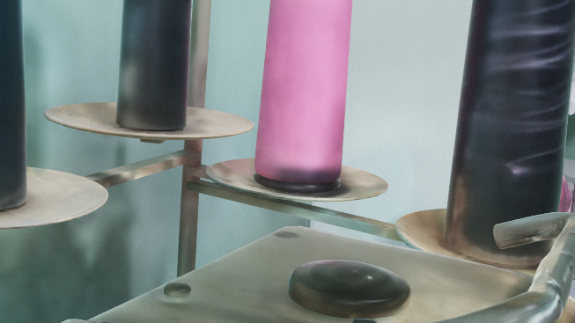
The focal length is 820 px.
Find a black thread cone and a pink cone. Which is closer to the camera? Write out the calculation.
Black thread cone: pixel (154, 48), depth ~ 47.7 cm
Pink cone: pixel (312, 146), depth ~ 53.5 cm
Compare the depths: 47.7 < 53.5
Closer to the camera: black thread cone
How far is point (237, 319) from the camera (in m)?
0.201
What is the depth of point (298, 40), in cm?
52.5
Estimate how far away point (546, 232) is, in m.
0.254
